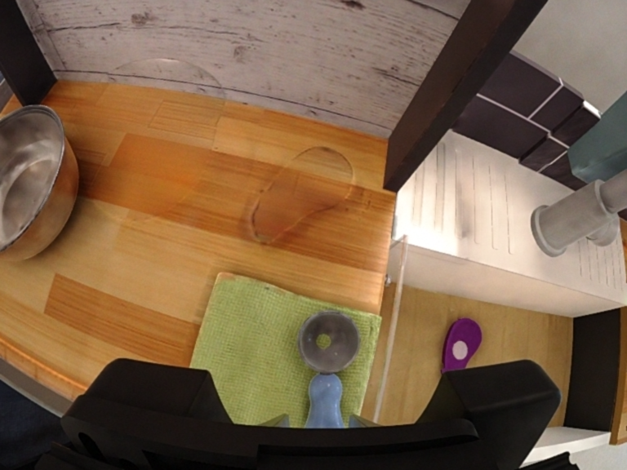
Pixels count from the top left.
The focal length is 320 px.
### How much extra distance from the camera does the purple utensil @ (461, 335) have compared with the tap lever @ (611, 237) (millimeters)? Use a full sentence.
Taking the tap lever @ (611, 237) as the reference, the purple utensil @ (461, 335) is farther away by 102 mm.

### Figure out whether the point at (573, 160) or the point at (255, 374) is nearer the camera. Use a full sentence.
Between the point at (573, 160) and the point at (255, 374), the nearer to the camera turns out to be the point at (255, 374).

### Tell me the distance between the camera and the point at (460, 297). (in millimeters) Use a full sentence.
The scene depth at the point at (460, 297) is 321 mm.

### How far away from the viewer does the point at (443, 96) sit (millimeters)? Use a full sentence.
Seen from the camera, the point at (443, 96) lies at a depth of 143 mm.

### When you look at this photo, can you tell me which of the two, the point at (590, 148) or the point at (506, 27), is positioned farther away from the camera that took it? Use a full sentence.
Depth comparison of the point at (590, 148) and the point at (506, 27): the farther is the point at (590, 148).

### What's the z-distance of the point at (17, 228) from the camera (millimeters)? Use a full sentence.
From where the picture was taken, the point at (17, 228) is about 174 mm away.

